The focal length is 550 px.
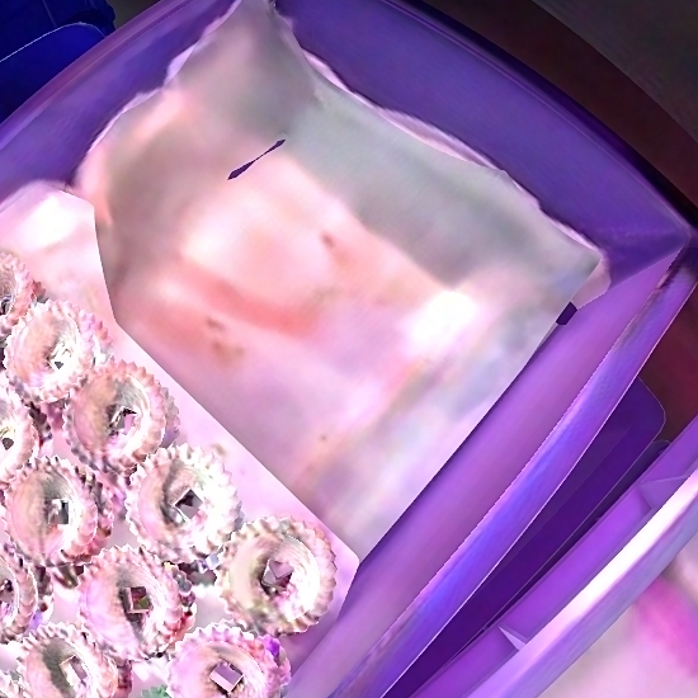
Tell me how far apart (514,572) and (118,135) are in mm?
407

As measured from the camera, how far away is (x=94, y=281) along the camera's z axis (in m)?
0.352

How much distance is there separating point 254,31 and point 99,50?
11.9cm

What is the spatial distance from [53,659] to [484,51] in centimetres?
44.0

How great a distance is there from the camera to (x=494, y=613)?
0.322 m

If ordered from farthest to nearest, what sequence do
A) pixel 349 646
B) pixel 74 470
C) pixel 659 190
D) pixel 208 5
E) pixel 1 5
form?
pixel 1 5, pixel 208 5, pixel 659 190, pixel 74 470, pixel 349 646

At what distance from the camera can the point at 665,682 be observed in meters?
0.318

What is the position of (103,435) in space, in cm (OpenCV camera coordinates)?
(-13.6, 4.4, 28.3)

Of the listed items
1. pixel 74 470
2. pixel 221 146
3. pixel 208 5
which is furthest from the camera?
pixel 221 146

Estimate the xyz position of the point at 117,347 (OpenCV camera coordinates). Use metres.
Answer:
(-0.154, -0.005, 0.349)

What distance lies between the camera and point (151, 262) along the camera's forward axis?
39.4cm

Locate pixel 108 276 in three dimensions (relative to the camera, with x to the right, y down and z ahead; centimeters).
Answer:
(-17.7, -5.9, 38.3)

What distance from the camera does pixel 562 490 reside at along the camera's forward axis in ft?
1.219

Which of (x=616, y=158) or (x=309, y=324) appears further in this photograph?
(x=309, y=324)

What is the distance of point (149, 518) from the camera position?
263 millimetres

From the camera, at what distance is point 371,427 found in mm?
359

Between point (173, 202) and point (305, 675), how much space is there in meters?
0.336

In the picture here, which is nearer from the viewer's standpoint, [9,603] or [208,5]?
[9,603]

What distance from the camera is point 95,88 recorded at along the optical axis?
0.313 metres

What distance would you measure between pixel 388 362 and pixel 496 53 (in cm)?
21.7

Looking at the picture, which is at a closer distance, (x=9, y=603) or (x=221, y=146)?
(x=9, y=603)

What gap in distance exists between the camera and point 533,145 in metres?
0.333

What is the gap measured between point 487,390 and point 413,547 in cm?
13.0
